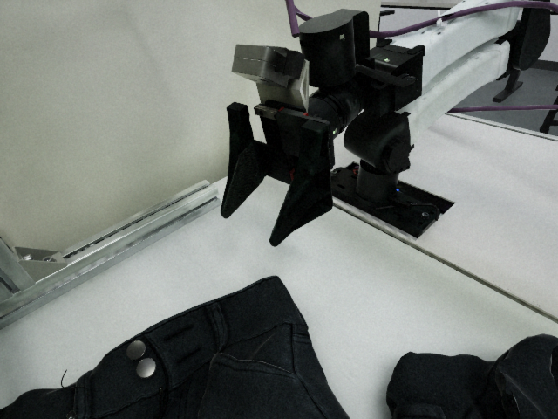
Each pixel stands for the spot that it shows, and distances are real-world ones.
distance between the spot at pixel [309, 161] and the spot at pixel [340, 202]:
26.9 centimetres
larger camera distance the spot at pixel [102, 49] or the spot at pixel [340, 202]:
the spot at pixel [340, 202]
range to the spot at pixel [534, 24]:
42.8 centimetres
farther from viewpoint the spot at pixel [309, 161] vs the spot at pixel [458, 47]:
the spot at pixel [458, 47]
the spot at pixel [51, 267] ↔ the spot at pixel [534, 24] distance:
71.8 centimetres
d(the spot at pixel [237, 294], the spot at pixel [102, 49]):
38.6 centimetres
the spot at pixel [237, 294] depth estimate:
36.0 centimetres
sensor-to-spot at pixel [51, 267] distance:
39.9 centimetres
